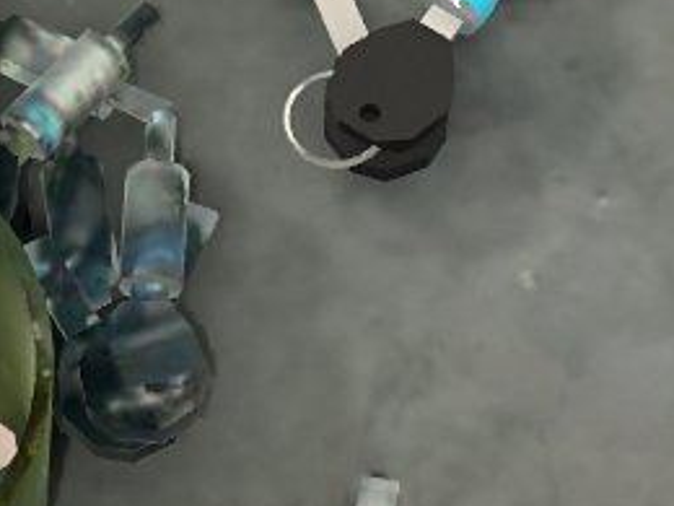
Pixel x=27, y=32 is how far from the camera?
A: 2096 millimetres
B: 4472 millimetres
C: 460 millimetres
D: 982 millimetres
D: 982 millimetres
How far away from the viewer does pixel x=483, y=11 sit?
A: 689 millimetres
B: 986 millimetres
B: 986 millimetres
Pixel x=27, y=32 from pixel x=107, y=341, distance?
A: 68 millimetres
B: 143 millimetres
A: 68 millimetres
